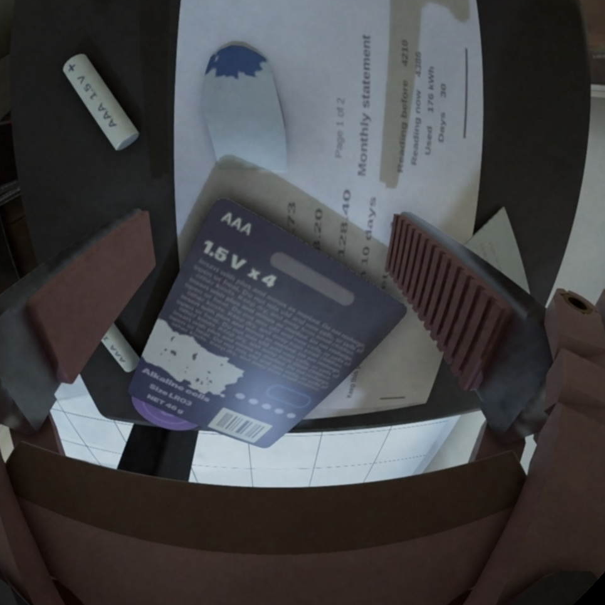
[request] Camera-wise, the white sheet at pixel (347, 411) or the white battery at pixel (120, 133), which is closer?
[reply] The white battery.
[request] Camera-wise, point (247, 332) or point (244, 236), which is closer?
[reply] Point (244, 236).
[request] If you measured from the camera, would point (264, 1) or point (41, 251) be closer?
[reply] Point (264, 1).
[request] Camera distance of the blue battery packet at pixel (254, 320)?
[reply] Around 118 millimetres.
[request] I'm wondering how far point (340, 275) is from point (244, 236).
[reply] Around 37 millimetres.
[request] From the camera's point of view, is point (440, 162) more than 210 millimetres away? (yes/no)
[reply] No.
